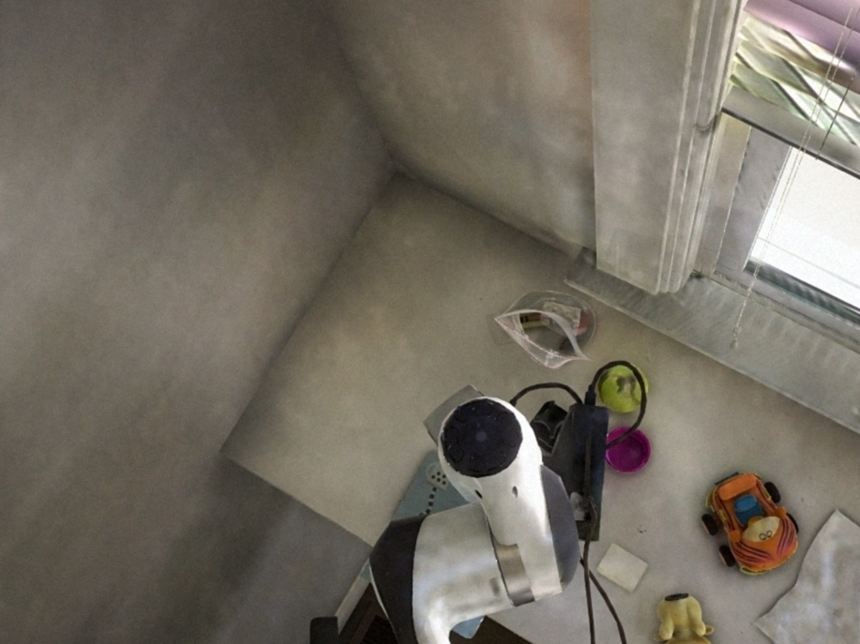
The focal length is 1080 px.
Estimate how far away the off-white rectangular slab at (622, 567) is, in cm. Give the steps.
Physical size ~ 5.0 cm
Endpoints: (603, 556), (639, 578)
Apparent size = sqrt((639 - 603)**2 + (578 - 556)**2) = 42 px
Distance from the camera = focal length * physical size / apparent size = 1080 * 5.0 / 42 = 128.6 cm
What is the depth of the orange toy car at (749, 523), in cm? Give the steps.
Physical size ~ 12.2 cm
Endpoints: (724, 477), (774, 568)
Apparent size = sqrt((774 - 724)**2 + (568 - 477)**2) = 104 px
Distance from the camera = focal length * physical size / apparent size = 1080 * 12.2 / 104 = 126.7 cm
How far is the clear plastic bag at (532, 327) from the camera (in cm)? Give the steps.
Physical size ~ 14.1 cm
Endpoints: (486, 321), (592, 336)
Apparent size = sqrt((592 - 486)**2 + (336 - 321)**2) = 107 px
Distance from the camera = focal length * physical size / apparent size = 1080 * 14.1 / 107 = 142.3 cm
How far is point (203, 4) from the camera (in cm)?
96.0
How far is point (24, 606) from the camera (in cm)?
118.1
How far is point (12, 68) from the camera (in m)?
0.799
